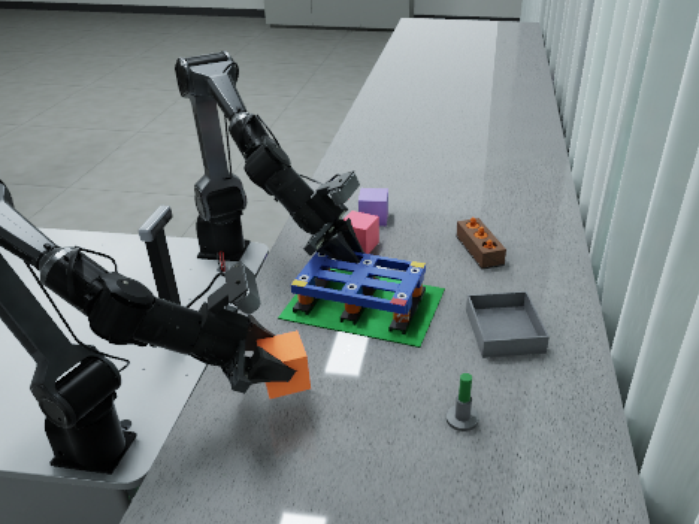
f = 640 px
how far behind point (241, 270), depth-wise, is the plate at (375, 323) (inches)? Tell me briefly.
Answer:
Something like 9.9 inches.
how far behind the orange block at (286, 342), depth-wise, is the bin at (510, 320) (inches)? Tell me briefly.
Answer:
Something like 7.0 inches.
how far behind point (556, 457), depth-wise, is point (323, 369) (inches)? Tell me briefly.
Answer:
Something like 6.5 inches.
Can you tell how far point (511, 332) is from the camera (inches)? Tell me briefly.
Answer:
It's roughly 40.7 inches from the lens.
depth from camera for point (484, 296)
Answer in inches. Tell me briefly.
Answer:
Roughly 42.3 inches from the viewpoint.
